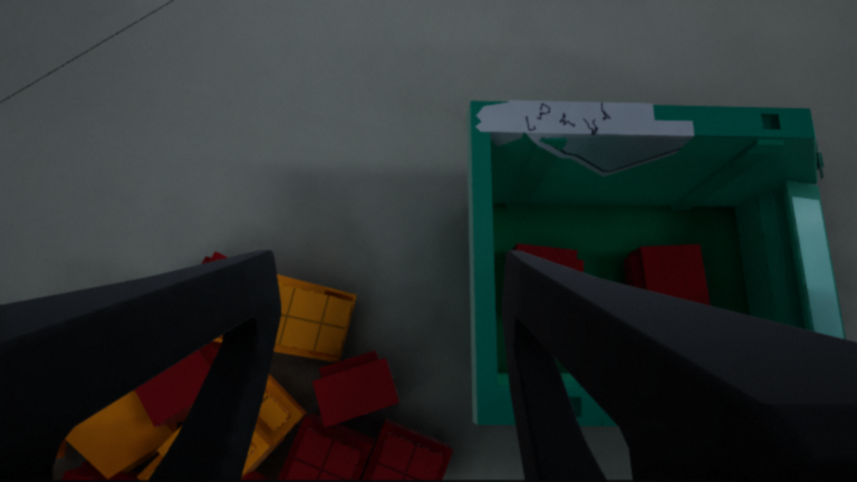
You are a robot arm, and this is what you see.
Hey, is the red block at (375, 383) within 300 millimetres of your fingertips right now?
Answer: Yep.
Specify the displacement of the fingertips to the surface at (788, 57), resolved along the gripper's left-right, up-down and forward-back axes.
Answer: Right by 210 millimetres, up by 7 millimetres, forward by 232 millimetres.
is the surface at (221, 217) left of the jaws
Answer: Yep.
distance camera the surface at (221, 217)
Answer: Approximately 273 millimetres.
I want to know the distance between the gripper fingertips and the surface at (494, 244).
Answer: Approximately 172 millimetres.
